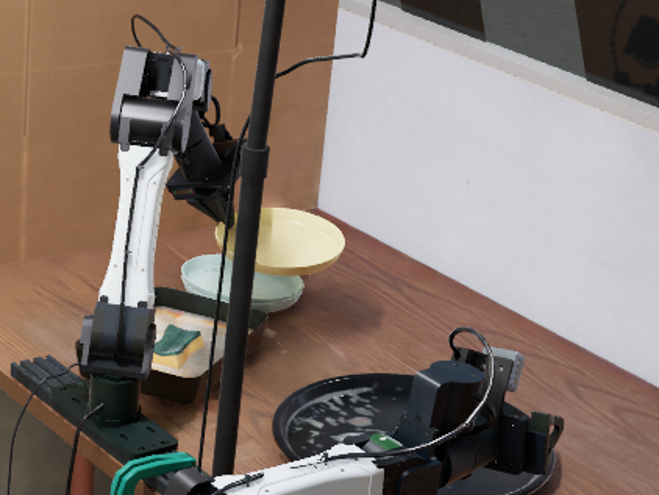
The photo places the spot at pixel (606,41) at a depth of 2.58 m.
The photo places the spot at pixel (32,419) at a depth of 2.90 m.
The photo places the spot at pixel (511,170) at a depth of 2.72 m.
The photo places the spot at pixel (325,342) at a depth of 2.57 m.
